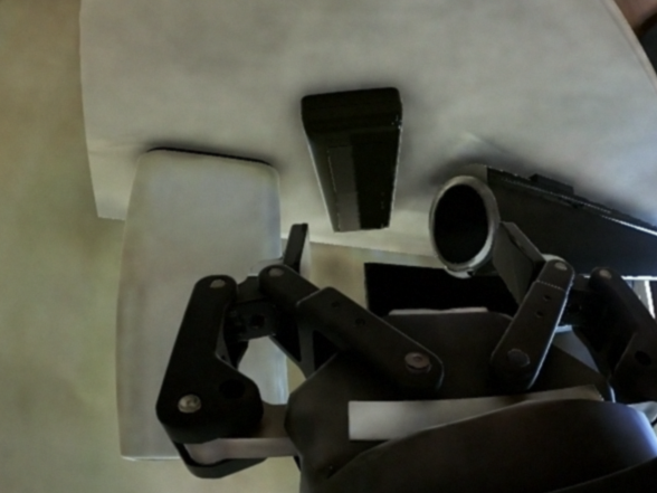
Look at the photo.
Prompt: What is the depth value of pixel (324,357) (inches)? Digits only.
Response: 4.1

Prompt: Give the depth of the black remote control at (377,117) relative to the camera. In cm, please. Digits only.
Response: 17.7

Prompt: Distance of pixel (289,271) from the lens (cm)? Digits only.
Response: 11.6

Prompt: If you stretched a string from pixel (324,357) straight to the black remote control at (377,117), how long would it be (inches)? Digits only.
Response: 4.9

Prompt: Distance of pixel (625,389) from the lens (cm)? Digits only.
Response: 7.1

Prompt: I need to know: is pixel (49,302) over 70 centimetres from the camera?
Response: Nope.

